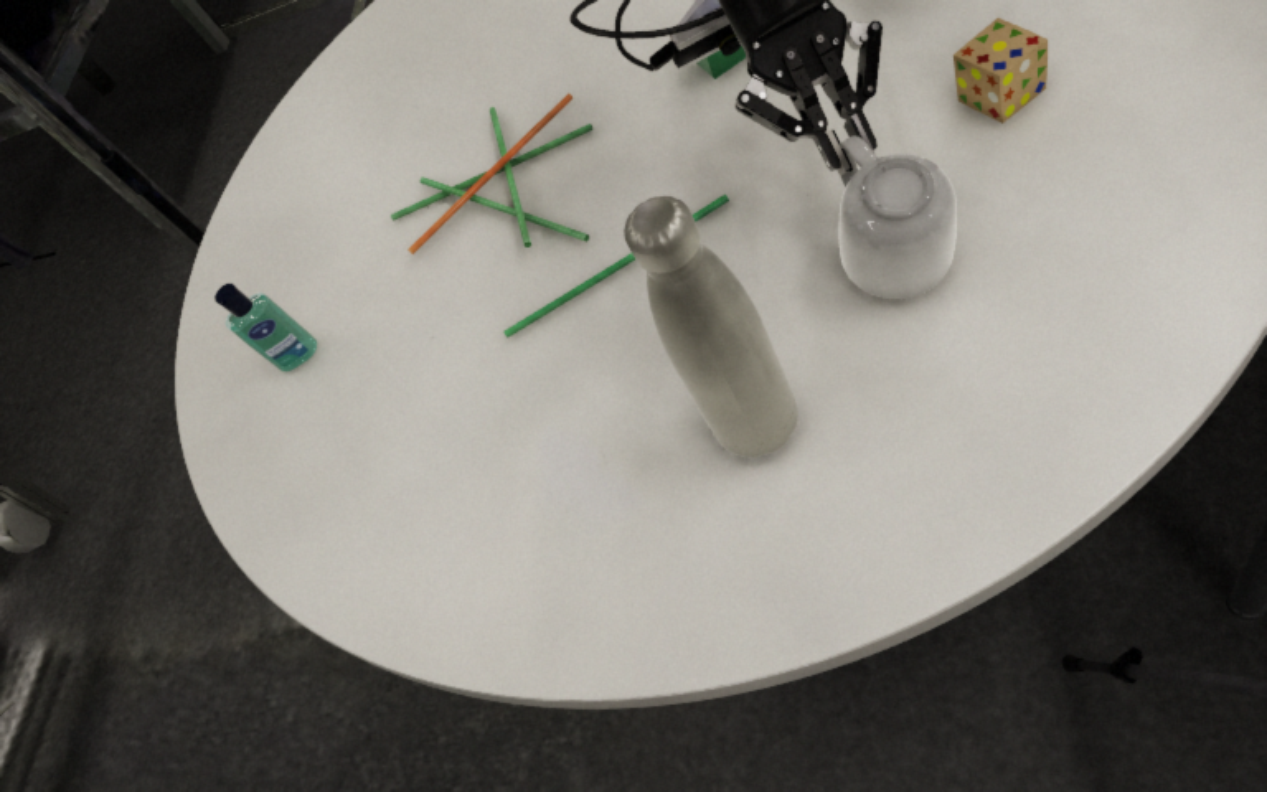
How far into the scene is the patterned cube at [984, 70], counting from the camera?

about 78.2 cm

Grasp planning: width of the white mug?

about 8.5 cm

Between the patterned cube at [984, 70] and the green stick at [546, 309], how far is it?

about 43.9 cm

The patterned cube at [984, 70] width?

about 8.6 cm

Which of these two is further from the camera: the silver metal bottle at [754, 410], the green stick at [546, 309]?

the green stick

